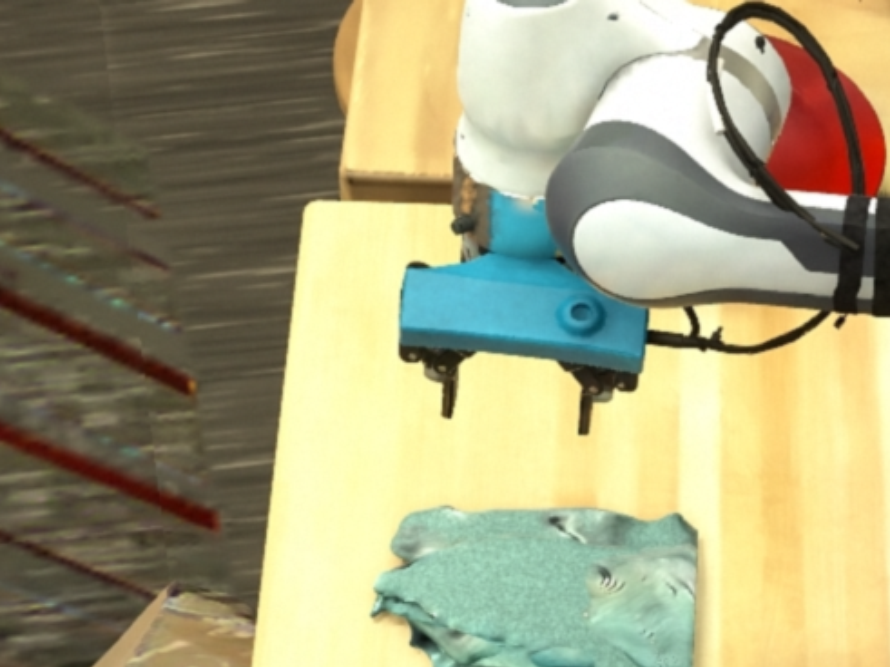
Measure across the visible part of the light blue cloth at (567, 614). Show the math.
True span: about 20.0 cm
Edge pixels: (373, 607), (694, 619)
Span in the image = sqrt((694 - 373)^2 + (619 - 607)^2) = 321 px
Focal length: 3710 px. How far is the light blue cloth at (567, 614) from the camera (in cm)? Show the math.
Depth = focal length * true span / span in the image = 3710 * 20.0 / 321 = 231.2 cm
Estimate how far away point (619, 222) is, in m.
1.900
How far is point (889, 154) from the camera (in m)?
2.617
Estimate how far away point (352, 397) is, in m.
2.451
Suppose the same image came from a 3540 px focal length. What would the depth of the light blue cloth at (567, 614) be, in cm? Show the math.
Depth = focal length * true span / span in the image = 3540 * 20.0 / 321 = 220.6 cm
